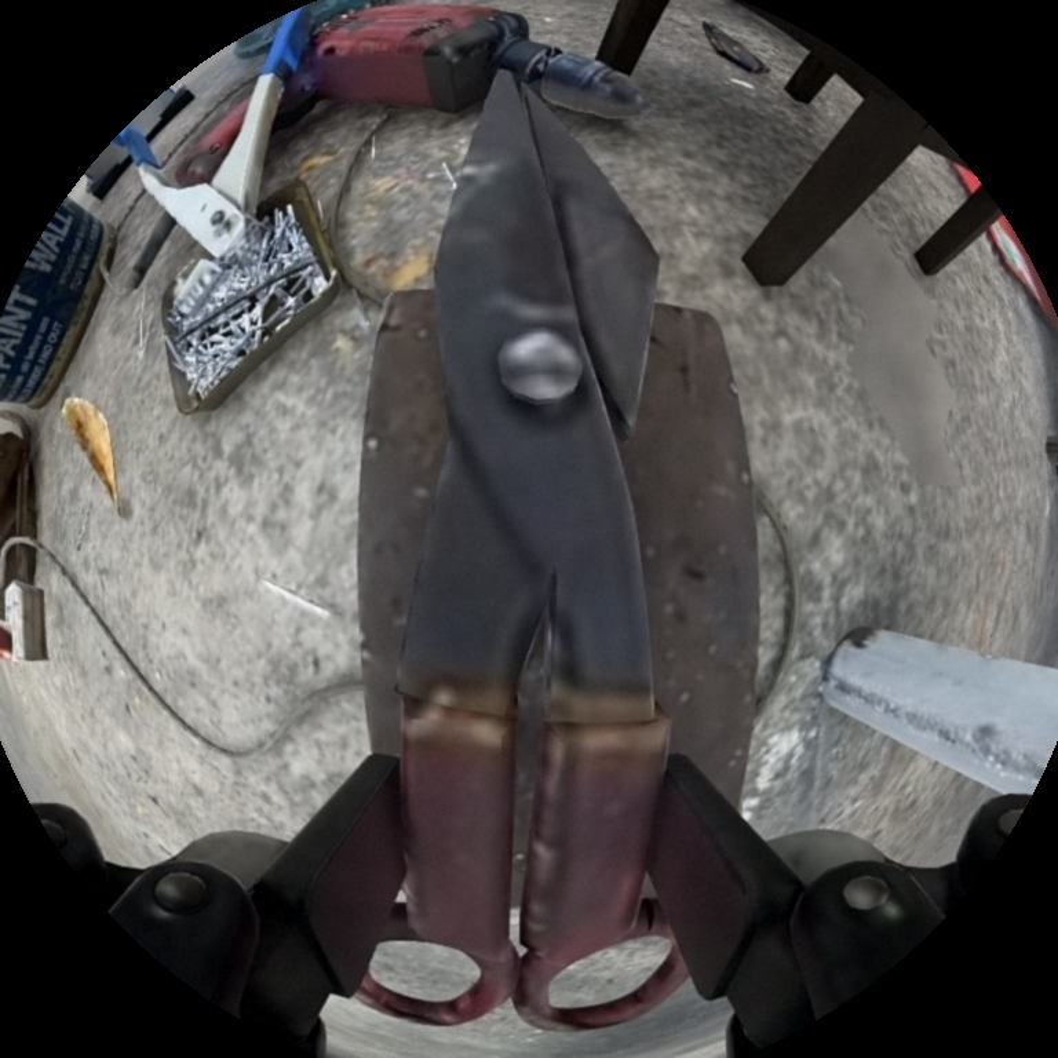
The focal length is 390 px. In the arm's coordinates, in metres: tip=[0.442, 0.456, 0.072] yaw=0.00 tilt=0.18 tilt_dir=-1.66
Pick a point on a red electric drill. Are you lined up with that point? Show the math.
Red electric drill: at (577, 90)
Where the gripper would land: (530, 687)
Offset right in the image ≈ 0.023 m
Offset up in the image ≈ 0.264 m
Image right, in the arm's axes = (cos(yaw), sin(yaw)) = (cos(0.00), sin(0.00)) = (1.000, 0.000)
Image up, in the arm's axes = (-sin(yaw), cos(yaw)) = (0.000, 1.000)
Move = offset right × image right + offset up × image up = 0.023 × (1.000, 0.000) + 0.264 × (0.000, 1.000) = (0.023, 0.264) m
Goal = tip + move = (0.442, 0.456) + (0.023, 0.264) = (0.465, 0.720) m
Distance to move = √(0.023² + 0.264²) = 0.265 m
Lined up (within 0.02 m)? 0.265 ≥ 0.02, so no
